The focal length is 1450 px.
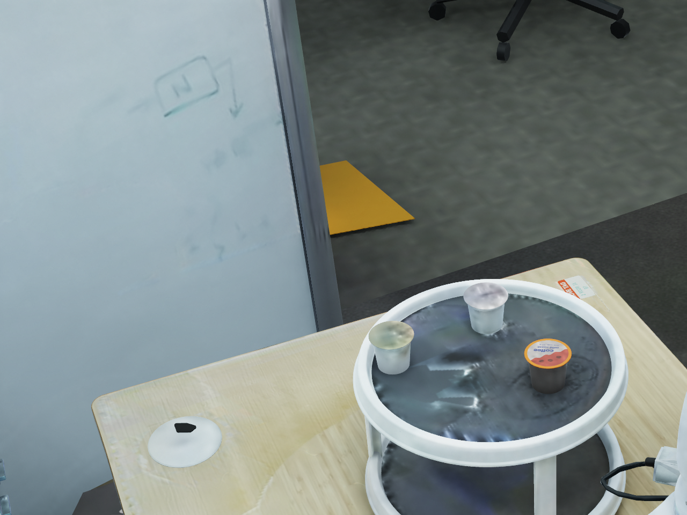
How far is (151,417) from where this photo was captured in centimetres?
187.7

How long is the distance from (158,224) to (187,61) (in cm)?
28.7

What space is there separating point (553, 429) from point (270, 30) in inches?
40.99

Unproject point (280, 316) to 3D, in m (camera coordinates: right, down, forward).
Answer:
(-0.116, 0.108, 2.653)

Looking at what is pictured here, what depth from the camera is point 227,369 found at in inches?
76.51

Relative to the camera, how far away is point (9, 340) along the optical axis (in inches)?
93.02

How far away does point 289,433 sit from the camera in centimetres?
182.8

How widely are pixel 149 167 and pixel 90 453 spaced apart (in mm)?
552

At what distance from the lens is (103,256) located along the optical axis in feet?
7.825

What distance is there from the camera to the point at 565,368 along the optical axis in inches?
61.79

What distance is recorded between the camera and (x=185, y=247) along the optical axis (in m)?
2.467

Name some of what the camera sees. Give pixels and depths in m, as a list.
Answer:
- white cup (391, 335): 1.620 m

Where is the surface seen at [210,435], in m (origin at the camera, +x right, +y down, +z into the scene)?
(-0.169, 0.226, 1.834)

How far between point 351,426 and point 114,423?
311 millimetres

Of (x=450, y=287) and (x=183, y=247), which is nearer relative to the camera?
(x=450, y=287)

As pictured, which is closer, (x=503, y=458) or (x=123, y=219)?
(x=503, y=458)

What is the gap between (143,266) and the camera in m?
2.437

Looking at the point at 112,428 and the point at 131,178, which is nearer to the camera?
the point at 112,428
